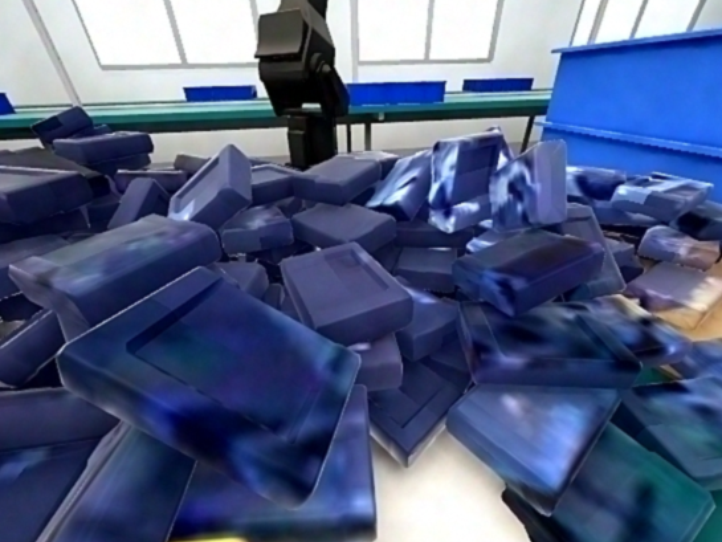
The image puts the spot at pixel (698, 350) at a depth of 0.12 m.
Of the spot at pixel (386, 472) and the spot at pixel (570, 468), the one nearer the lens is the spot at pixel (570, 468).
Relative to the camera, the spot at pixel (531, 369) sits at a depth of 0.09 m.
